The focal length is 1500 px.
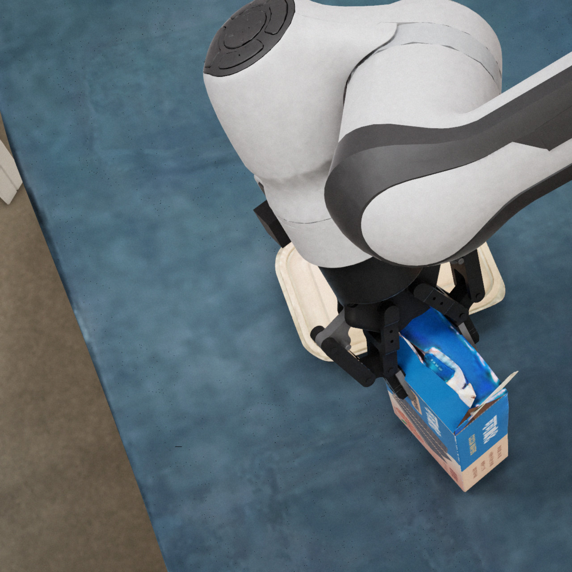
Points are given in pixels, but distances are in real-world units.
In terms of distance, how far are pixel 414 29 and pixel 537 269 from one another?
51.1cm

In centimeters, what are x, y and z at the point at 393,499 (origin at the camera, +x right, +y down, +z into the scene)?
(9.4, 18.6, 130.6)

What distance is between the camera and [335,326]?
1.071 meters

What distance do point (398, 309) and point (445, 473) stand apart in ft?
0.947

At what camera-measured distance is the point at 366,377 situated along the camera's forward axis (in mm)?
1096

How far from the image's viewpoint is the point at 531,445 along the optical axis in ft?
4.286

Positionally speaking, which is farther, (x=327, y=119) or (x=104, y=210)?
(x=104, y=210)

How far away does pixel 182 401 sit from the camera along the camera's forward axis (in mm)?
1366

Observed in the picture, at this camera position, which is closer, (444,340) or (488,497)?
(444,340)

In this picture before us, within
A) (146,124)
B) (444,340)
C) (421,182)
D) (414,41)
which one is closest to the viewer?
(421,182)

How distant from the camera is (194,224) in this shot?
4.696ft

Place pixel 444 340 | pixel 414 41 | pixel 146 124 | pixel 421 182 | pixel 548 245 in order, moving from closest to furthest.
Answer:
1. pixel 421 182
2. pixel 414 41
3. pixel 444 340
4. pixel 548 245
5. pixel 146 124

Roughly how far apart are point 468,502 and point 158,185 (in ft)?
1.409

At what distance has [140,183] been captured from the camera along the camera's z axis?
4.776 feet

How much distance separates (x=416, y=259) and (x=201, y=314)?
55.3cm

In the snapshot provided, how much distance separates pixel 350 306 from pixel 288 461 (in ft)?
1.019

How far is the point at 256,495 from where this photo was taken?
4.344 ft

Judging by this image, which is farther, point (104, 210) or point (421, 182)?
point (104, 210)

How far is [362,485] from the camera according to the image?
131.4cm

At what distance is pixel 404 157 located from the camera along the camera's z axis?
2.720ft

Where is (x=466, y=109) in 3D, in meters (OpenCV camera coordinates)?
(0.104, -0.102, 0.862)

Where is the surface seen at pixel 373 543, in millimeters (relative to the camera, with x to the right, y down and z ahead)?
(75, 222, 1294)

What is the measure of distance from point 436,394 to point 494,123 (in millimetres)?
336
